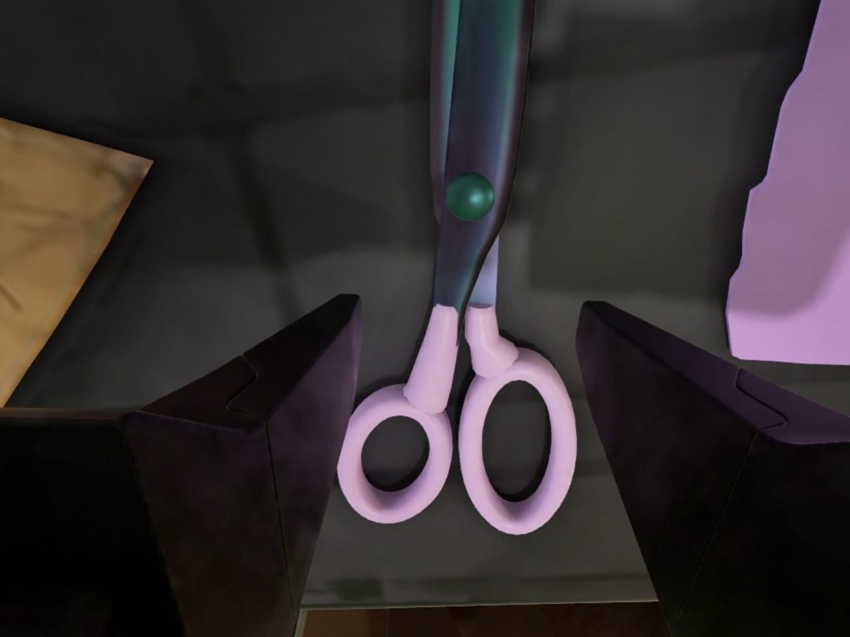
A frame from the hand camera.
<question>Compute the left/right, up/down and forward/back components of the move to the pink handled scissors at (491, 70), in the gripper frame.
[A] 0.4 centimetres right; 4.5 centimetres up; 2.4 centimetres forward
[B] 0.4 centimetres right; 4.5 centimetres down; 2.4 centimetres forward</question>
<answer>A</answer>
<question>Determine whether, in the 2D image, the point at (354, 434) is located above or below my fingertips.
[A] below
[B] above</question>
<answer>A</answer>
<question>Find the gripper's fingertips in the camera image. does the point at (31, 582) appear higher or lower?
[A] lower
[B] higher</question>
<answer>A</answer>
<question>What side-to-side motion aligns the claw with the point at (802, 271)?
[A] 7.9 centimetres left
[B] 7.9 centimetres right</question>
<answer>B</answer>
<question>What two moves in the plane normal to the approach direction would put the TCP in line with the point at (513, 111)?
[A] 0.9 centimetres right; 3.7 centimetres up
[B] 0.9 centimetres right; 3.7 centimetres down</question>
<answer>A</answer>
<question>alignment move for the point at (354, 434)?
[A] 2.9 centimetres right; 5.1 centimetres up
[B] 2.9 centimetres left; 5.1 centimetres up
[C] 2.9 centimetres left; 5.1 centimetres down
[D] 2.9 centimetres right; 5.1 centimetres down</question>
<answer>C</answer>
